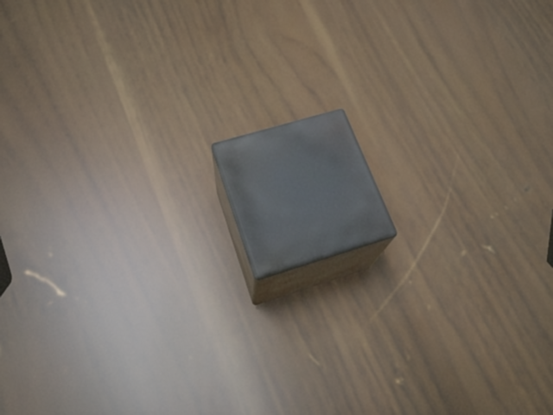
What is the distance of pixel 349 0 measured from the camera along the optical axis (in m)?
0.30

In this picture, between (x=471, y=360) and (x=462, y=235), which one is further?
(x=462, y=235)

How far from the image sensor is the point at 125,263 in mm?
237

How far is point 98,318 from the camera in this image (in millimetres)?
228

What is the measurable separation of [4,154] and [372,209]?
0.561 feet

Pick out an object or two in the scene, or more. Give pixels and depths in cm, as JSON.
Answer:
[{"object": "gray block", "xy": [324, 219], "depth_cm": 19.9}]

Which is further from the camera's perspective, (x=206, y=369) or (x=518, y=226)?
(x=518, y=226)

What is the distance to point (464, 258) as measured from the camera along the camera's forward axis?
0.25m

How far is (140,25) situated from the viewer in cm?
28.3

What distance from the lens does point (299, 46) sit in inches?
11.18

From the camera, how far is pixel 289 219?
0.20 meters

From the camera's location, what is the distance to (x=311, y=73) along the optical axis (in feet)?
0.91

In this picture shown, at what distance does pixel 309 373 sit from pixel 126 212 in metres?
0.11

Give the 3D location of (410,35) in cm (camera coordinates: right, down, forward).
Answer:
(7.1, -9.1, 29.0)

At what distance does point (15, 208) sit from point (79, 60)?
8.2 centimetres

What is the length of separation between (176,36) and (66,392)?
0.18 m

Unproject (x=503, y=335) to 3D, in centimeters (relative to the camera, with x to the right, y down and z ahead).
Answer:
(9.8, 5.5, 23.5)
